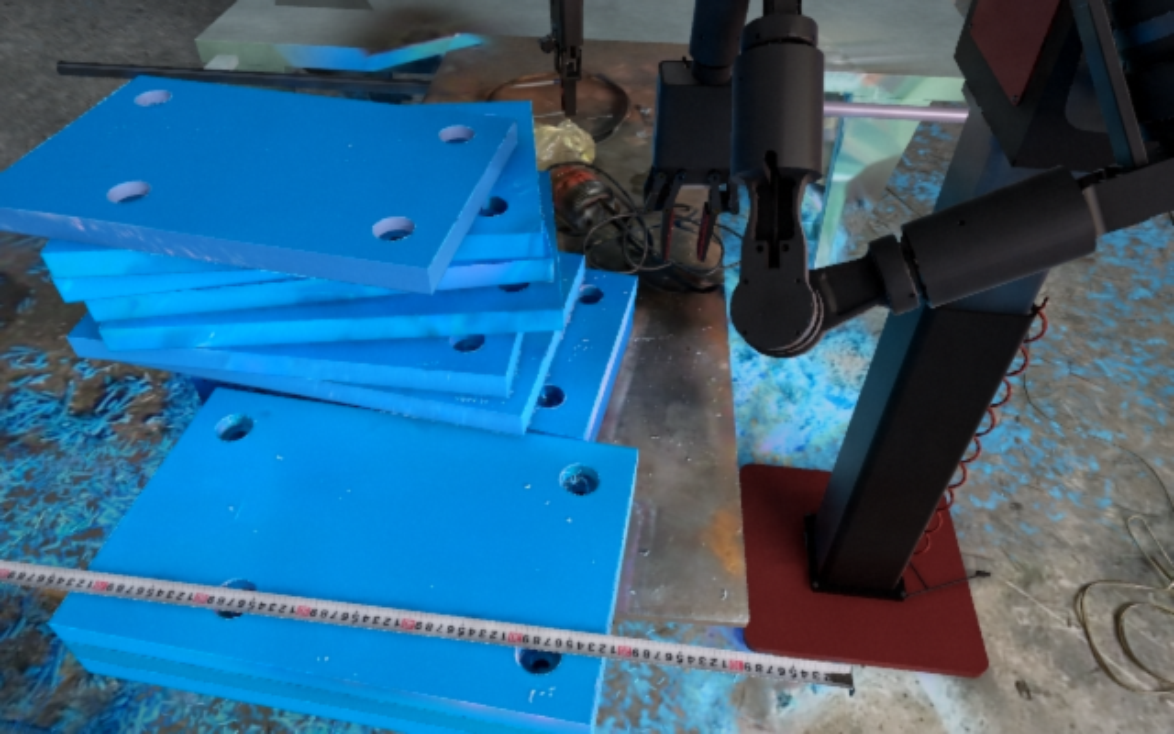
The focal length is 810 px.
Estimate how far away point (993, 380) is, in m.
1.240
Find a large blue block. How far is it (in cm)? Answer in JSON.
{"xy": [235, 164], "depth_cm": 87.0}
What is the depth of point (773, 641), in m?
1.579
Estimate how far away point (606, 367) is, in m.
0.975
